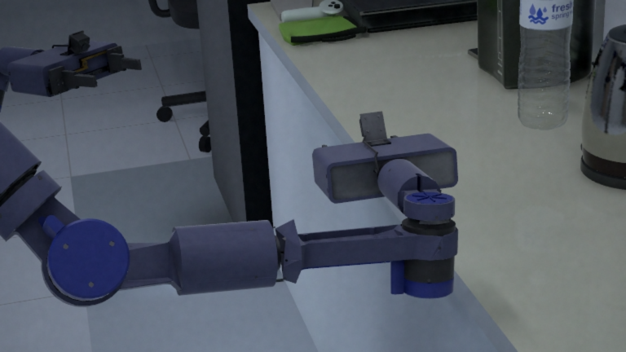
depth of the clear water bottle seen at <538, 41>
Use m. Use a full sentence.
In camera coordinates, the clear water bottle seen at <538, 41> has a depth of 1.86 m.
How far away from the viewer does the surface at <77, 321> sit? Use m. Use a full sentence.
The surface at <77, 321> appears at a camera distance of 2.86 m.
Can you see whether the surface at <427, 163> or the surface at <231, 188> is farther from the camera? Use a full sentence.
Of the surface at <427, 163> and the surface at <231, 188>, the one farther from the camera is the surface at <231, 188>.
Give me the depth of the surface at <215, 33>. Use m. Use a full sentence.
The camera sees the surface at <215, 33> at a depth of 3.08 m.
How far does the surface at <225, 18> lie from the point of view of this shot? Use m. Use a full sentence.
In camera coordinates, the surface at <225, 18> has a depth of 2.86 m.
From this vantage point, how far off is the surface at <504, 265>? Use m. Use a full sentence.
The estimated depth of the surface at <504, 265> from the camera is 1.50 m.
